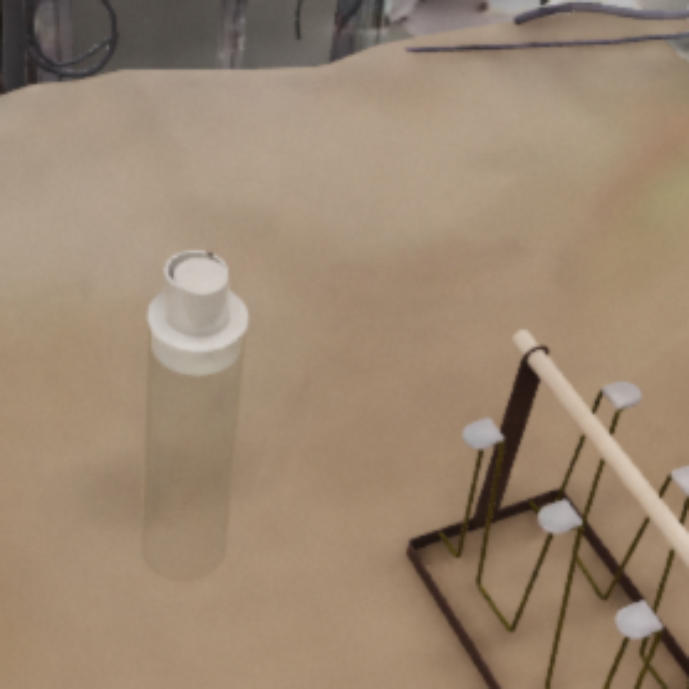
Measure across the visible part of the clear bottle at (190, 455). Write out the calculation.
Actual size ≈ 5.7 cm
Opposite edges: (144, 454), (235, 457)
Apparent size = sqrt((235 - 144)^2 + (457 - 454)^2) = 91 px
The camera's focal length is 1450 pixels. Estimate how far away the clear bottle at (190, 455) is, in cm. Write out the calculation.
Depth = focal length * actual size / apparent size = 1450 * 5.7 / 91 = 90.8 cm
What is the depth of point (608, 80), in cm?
150.5
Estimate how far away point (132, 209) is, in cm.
127.6
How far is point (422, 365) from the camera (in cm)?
115.8
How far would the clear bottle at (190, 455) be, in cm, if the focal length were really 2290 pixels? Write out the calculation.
Depth = focal length * actual size / apparent size = 2290 * 5.7 / 91 = 143.4 cm
